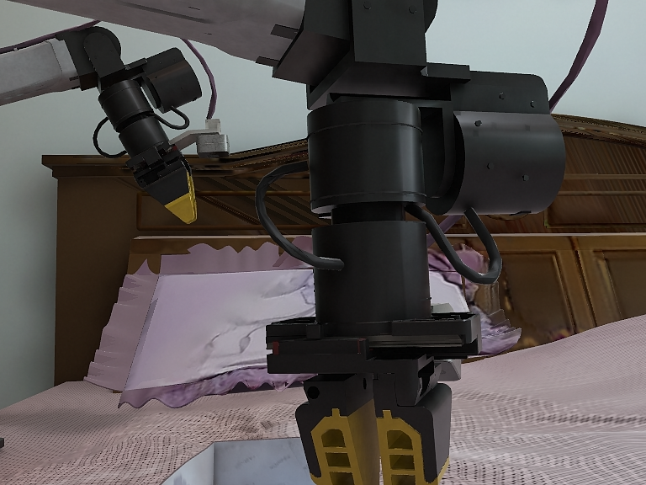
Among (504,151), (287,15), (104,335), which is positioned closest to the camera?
(287,15)

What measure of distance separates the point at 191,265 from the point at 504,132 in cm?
121.0

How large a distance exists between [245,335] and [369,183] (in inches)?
37.35

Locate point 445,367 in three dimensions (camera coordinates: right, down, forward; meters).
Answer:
(0.070, 0.071, 0.371)

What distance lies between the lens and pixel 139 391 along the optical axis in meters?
1.120

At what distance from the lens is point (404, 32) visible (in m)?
0.295

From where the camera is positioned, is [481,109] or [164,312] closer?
[481,109]

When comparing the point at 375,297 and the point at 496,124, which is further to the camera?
the point at 496,124

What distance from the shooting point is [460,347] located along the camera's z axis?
0.985 feet

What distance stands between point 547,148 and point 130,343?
1052mm

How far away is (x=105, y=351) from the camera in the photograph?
3.988 feet

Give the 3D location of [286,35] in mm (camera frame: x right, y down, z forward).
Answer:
(-17, -95, 301)

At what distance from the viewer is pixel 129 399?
3.589 ft

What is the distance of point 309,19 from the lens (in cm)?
28.9

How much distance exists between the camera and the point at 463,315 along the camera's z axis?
326 millimetres

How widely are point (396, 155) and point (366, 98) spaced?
32mm

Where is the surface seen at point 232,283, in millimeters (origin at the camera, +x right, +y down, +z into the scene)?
(-189, 86, 1381)

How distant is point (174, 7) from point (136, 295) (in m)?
1.145

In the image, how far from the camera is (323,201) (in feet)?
1.011

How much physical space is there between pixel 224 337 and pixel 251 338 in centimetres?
5.2

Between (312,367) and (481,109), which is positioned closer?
(312,367)

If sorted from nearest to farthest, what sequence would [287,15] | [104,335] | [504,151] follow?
[287,15] < [504,151] < [104,335]

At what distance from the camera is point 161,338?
1230 mm
